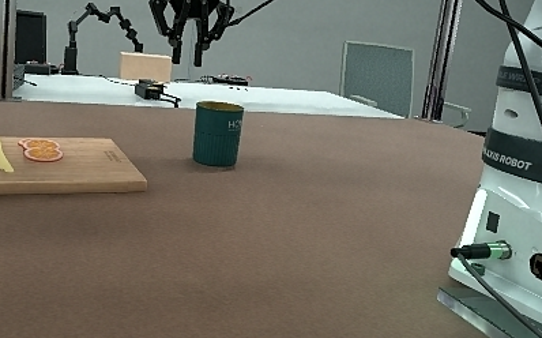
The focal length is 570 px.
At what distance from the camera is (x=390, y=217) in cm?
82.2

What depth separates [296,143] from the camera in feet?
3.97

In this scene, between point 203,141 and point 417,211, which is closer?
point 417,211

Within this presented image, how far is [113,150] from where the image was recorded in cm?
89.3

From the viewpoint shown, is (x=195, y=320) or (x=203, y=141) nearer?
(x=195, y=320)

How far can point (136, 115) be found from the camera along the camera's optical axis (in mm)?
1290

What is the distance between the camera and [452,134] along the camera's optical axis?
1580 mm

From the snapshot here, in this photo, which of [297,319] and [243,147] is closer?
[297,319]

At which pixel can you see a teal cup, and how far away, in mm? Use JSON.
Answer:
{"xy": [217, 141], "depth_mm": 931}

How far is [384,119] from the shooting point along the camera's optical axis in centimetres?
169.3

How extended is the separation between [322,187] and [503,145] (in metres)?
0.38

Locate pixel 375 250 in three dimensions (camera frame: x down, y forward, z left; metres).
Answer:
(0.093, 0.698, -0.119)

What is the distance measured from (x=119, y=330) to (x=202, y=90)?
1504 mm

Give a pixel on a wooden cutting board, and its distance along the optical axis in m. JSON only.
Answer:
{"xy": [100, 158], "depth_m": 0.837}

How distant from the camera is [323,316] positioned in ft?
1.73

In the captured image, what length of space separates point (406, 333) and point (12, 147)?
61.6 cm

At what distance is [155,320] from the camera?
1.547 feet

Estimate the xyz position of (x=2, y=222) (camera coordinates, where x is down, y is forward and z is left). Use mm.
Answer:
(61, 608, 298)

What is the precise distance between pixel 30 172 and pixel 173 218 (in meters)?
0.21
